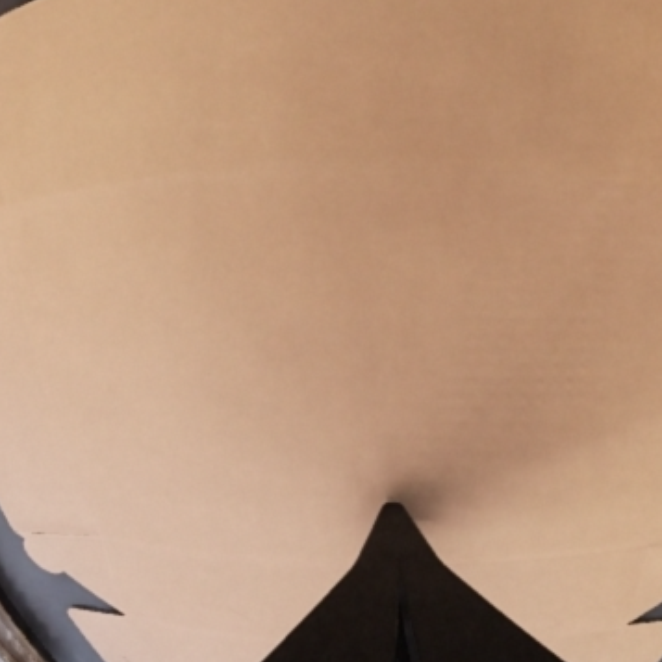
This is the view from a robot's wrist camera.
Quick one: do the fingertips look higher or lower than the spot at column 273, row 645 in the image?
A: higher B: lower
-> A
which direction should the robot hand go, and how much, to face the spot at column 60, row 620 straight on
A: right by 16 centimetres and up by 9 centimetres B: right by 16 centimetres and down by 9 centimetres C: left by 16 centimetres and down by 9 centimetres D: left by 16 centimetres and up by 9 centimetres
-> C
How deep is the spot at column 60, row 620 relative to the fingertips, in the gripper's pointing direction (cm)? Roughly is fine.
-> 1 centimetre
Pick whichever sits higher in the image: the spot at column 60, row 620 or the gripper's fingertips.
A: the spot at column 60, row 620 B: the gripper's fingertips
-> B
